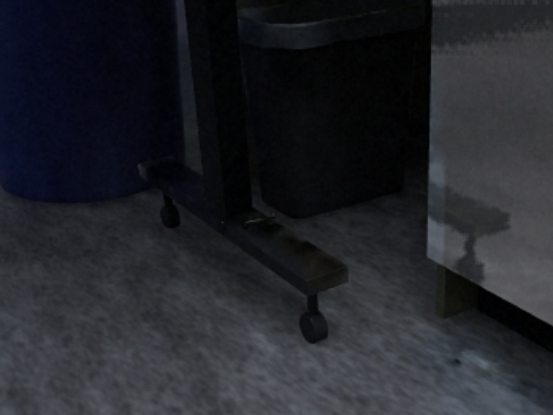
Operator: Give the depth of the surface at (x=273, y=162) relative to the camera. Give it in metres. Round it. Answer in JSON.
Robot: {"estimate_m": 1.6}
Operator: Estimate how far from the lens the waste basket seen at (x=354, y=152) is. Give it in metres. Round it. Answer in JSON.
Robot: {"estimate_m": 1.6}
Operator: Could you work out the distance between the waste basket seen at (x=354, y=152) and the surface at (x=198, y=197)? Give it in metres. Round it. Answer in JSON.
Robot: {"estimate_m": 0.4}
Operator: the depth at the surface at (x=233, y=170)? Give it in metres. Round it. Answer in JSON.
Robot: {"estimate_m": 1.3}
